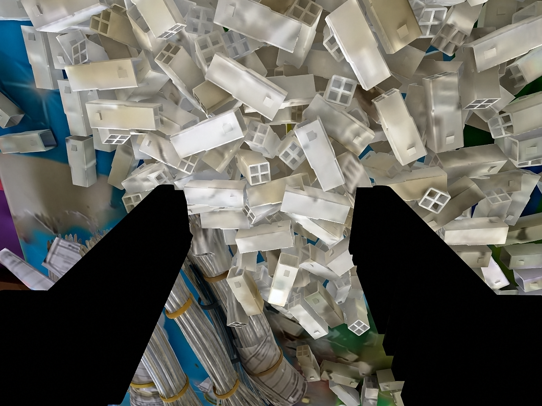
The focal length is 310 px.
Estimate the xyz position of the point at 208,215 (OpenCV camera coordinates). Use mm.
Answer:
(-31, 6, 153)

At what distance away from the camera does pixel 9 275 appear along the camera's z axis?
592 millimetres

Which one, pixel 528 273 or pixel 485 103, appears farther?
pixel 528 273

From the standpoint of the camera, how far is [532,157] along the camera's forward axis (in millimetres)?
118

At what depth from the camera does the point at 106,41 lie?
0.396 ft

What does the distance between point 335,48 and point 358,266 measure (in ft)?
0.253

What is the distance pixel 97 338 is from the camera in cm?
3.5

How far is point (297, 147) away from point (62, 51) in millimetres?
114

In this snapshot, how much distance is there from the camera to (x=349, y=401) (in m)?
0.223

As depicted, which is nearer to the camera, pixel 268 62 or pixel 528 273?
pixel 268 62

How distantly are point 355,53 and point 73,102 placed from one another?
13.2 cm

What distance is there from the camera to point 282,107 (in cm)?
11.7

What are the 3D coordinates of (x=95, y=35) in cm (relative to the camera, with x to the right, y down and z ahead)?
(-7.6, -7.3, 13.2)

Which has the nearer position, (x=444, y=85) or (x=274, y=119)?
(x=444, y=85)

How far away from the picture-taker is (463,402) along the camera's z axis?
33mm

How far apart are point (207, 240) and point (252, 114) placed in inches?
2.78

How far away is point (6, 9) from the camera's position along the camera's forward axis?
5.20 inches
